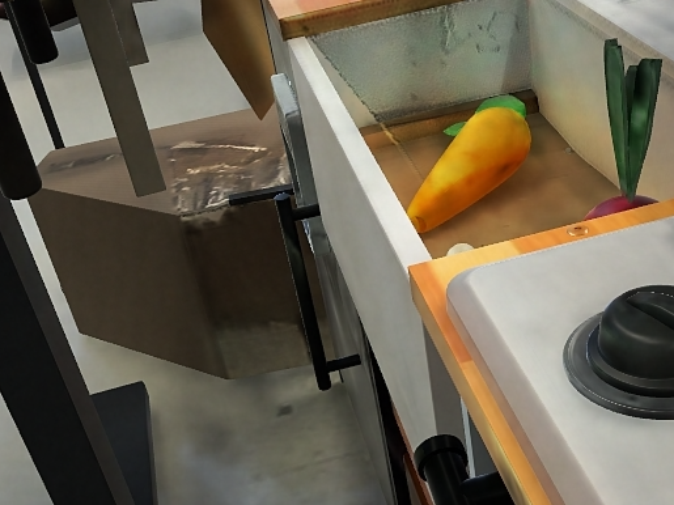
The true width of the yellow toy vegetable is 0.037 m.
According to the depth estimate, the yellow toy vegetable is 0.564 m from the camera.
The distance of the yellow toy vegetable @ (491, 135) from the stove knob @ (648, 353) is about 0.343 m.
